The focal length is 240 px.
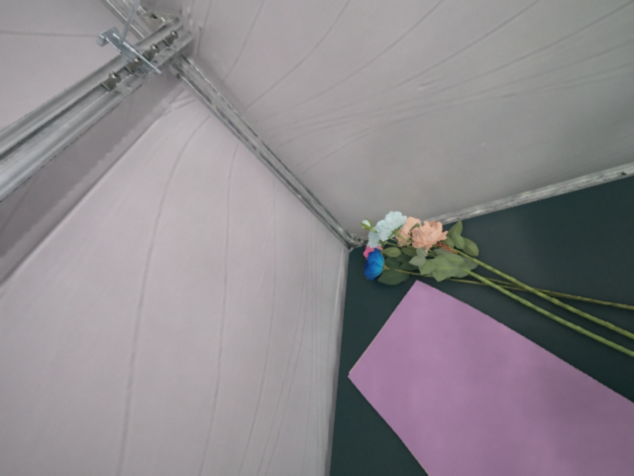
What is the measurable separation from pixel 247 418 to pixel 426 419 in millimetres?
288

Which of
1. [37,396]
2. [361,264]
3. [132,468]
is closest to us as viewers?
[37,396]

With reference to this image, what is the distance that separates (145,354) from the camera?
0.281 meters

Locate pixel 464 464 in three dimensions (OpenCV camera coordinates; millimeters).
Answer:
(210, 323, 342)

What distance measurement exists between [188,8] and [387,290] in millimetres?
612

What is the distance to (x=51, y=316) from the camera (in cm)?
22.8

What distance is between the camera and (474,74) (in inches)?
14.50

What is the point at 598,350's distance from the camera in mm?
326

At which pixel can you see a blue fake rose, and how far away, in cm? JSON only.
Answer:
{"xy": [375, 258], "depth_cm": 56.2}

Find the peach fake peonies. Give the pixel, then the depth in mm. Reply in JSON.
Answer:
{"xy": [429, 234], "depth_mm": 463}

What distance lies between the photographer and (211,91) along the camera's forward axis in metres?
0.415

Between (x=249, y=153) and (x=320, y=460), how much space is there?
0.629 meters

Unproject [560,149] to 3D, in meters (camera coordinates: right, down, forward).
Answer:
(0.452, -0.165, 0.446)

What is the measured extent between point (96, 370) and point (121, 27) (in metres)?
0.453

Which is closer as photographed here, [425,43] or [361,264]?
[425,43]

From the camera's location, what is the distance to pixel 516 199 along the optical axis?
0.535 m

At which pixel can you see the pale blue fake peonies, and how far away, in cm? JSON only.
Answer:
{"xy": [376, 235], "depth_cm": 59.7}

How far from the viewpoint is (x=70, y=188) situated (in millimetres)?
261

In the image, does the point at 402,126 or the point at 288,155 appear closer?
the point at 402,126

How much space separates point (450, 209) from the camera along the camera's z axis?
0.609m
